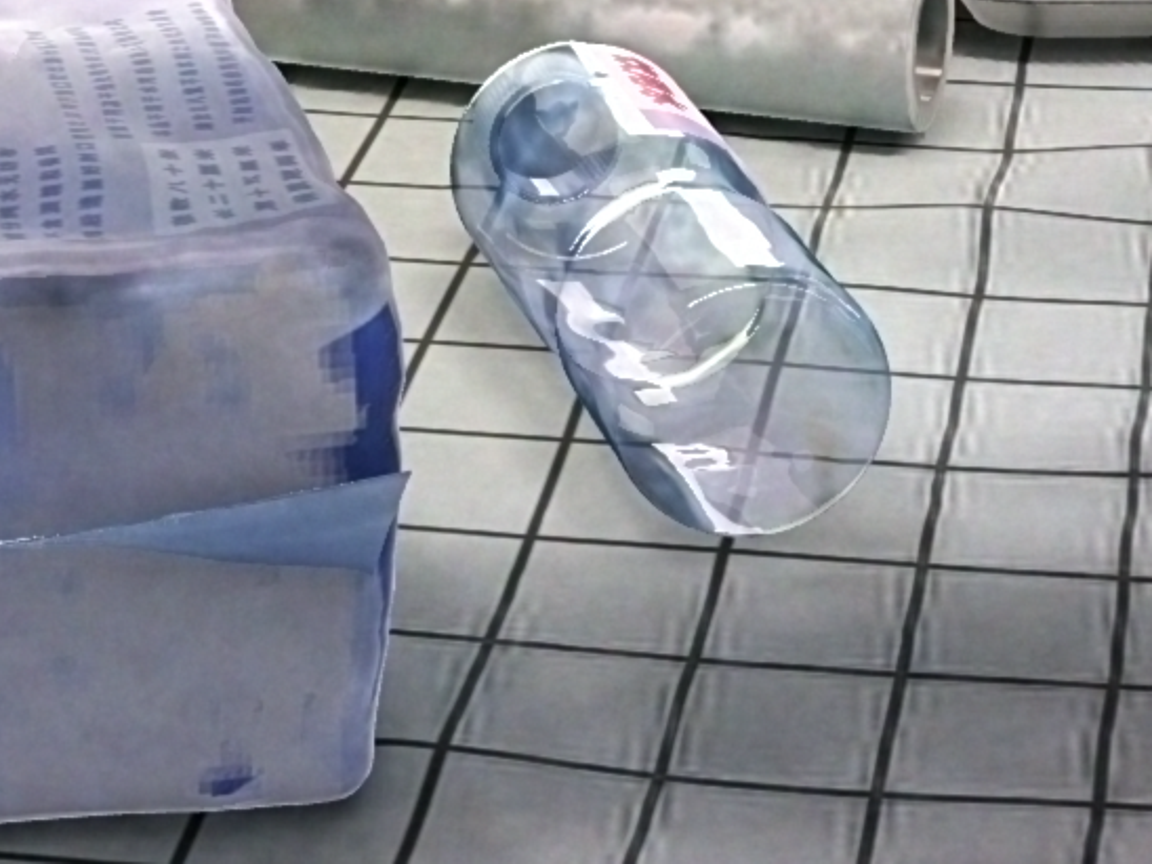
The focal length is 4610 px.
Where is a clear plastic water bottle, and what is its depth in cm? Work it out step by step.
Position in the image: (587, 223)
Edges: (565, 370), (767, 204)
Size in pixels = √((767 - 565)² + (370 - 204)²) = 261 px
True size ≈ 5.2 cm
Distance from the camera = focal length × true size / size in pixels = 4610 × 5.2 / 261 = 91.8 cm
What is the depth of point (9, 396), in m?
0.756
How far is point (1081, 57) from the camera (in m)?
1.152
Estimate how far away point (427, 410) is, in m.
0.950
